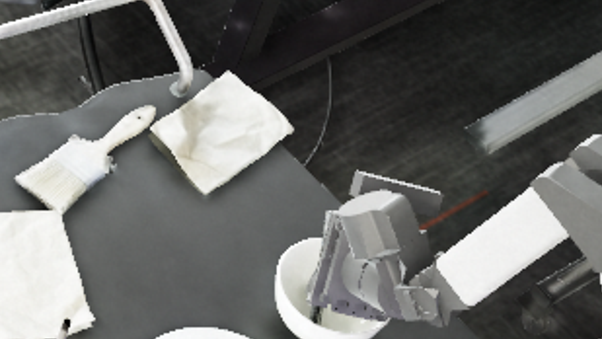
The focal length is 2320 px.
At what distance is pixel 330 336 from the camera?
95.13 inches

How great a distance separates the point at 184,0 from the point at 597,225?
1.864 meters

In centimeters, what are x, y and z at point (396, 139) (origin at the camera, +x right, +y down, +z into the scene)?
(15.4, -4.9, 374.7)

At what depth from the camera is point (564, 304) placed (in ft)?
11.844

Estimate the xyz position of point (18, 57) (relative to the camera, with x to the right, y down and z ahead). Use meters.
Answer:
(-0.442, -0.175, 3.622)

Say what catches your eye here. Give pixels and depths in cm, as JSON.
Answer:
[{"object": "wrinkled paper", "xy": [16, 246], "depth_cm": 244.3}, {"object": "paint brush", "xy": [84, 172], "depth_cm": 253.0}]

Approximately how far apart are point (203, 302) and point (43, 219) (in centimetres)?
19.3

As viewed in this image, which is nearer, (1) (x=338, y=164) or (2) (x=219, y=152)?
(2) (x=219, y=152)

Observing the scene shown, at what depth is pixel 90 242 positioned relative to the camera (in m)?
2.484

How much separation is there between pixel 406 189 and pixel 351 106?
1.419 m

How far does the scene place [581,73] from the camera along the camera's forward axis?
395.3 cm

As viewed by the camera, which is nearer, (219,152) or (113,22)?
(219,152)

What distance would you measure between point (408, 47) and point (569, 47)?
31.0 cm

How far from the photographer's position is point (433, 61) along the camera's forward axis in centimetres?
389.8

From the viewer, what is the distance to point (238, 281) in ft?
8.231

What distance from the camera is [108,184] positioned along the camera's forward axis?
254.7cm

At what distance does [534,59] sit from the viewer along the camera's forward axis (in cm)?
397.7
